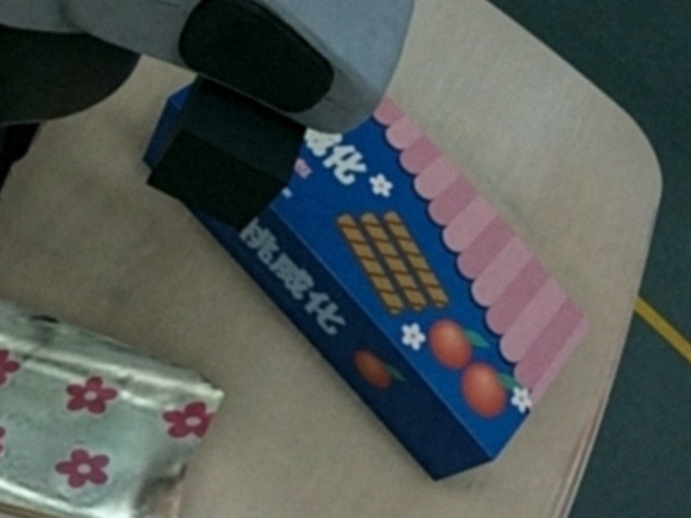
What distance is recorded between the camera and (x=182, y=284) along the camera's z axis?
1.080ft

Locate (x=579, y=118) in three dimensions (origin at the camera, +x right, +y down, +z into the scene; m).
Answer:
(0.165, -0.097, 0.502)

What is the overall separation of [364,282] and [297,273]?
0.100ft

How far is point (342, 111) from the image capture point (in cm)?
15.1

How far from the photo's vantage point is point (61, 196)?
323 mm

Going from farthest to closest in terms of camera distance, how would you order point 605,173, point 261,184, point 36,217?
1. point 605,173
2. point 36,217
3. point 261,184

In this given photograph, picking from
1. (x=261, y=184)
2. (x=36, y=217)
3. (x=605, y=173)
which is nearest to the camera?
(x=261, y=184)

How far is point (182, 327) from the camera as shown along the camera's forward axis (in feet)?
1.05

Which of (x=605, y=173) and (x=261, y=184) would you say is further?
(x=605, y=173)

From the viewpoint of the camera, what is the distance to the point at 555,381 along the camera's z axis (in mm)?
394

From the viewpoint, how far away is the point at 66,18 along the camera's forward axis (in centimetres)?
13.4

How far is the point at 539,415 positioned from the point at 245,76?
289 mm

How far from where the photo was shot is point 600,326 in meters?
0.43

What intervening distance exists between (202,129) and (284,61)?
2.2cm

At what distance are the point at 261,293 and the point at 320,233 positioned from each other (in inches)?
2.02

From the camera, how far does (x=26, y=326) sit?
268mm

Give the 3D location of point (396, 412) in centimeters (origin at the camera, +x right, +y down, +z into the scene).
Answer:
(2.3, 6.8, 32.7)

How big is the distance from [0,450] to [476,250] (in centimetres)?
22.1

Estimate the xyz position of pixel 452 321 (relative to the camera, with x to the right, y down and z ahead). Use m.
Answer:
(0.046, 0.026, 0.319)

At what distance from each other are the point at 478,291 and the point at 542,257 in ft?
0.37

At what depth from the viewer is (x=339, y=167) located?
329mm

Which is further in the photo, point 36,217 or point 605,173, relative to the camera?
point 605,173
